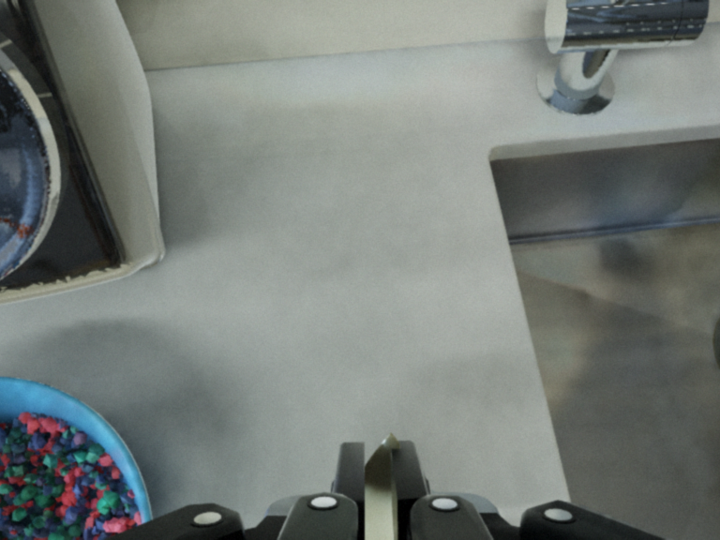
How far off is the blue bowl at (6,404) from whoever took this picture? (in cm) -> 29.6
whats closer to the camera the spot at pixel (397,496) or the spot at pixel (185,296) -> spot at pixel (397,496)
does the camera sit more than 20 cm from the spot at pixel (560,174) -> Yes.
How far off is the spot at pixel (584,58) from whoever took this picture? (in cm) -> 39.2
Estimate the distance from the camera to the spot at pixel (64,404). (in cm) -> 28.6
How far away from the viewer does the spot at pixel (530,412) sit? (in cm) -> 33.7
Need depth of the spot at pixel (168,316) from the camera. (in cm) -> 36.4
